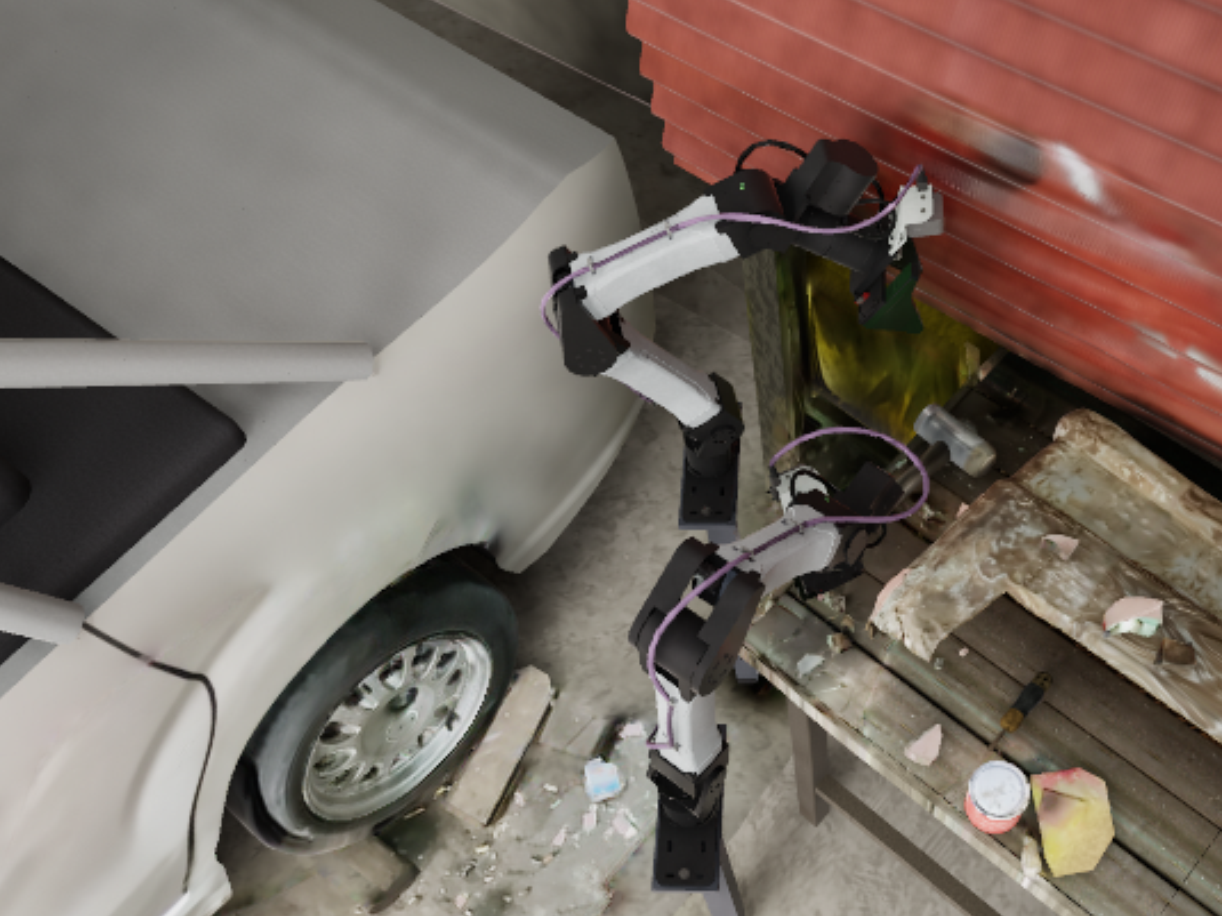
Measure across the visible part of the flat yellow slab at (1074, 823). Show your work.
Actual span: about 12.3 cm
Edges: (1065, 770), (1083, 872)
Apparent span = sqrt((1083 - 1065)^2 + (872 - 770)^2) = 104 px
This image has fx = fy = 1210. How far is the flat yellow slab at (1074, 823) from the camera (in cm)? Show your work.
Distance from the camera = focal length * actual span / apparent span = 1210 * 12.3 / 104 = 143.1 cm
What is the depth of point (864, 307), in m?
1.421
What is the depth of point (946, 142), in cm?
137.3
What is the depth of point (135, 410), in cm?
160.5
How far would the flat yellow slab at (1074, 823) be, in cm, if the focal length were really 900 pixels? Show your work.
Distance from the camera = focal length * actual span / apparent span = 900 * 12.3 / 104 = 106.4 cm
